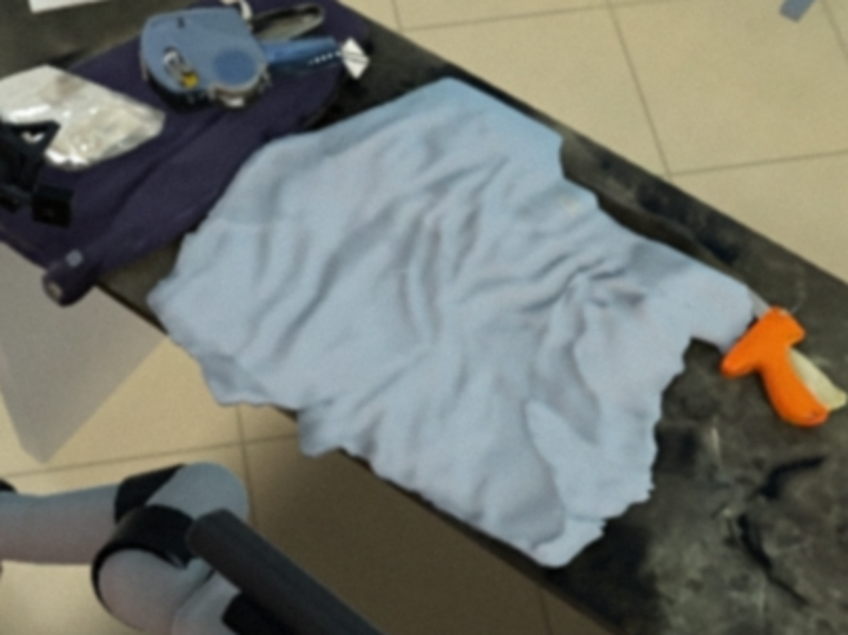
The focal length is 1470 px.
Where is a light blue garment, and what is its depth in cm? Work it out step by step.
Position in the image: (507, 315)
Endpoints: (236, 176), (653, 430)
Apparent size = √((653 − 236)² + (430 − 176)²) = 488 px
Physical size ≈ 57.3 cm
Distance from the camera = focal length × physical size ÷ apparent size = 1470 × 57.3 ÷ 488 = 172.6 cm
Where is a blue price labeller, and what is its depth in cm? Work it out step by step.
Position in the image: (233, 64)
Endpoints: (147, 80), (322, 23)
Apparent size = √((322 − 147)² + (80 − 23)²) = 184 px
Physical size ≈ 23.5 cm
Distance from the camera = focal length × physical size ÷ apparent size = 1470 × 23.5 ÷ 184 = 187.7 cm
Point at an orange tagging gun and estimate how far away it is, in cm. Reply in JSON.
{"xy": [773, 355], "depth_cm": 165.2}
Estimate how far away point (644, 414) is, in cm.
163.2
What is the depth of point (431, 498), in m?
1.58
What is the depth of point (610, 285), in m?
1.67
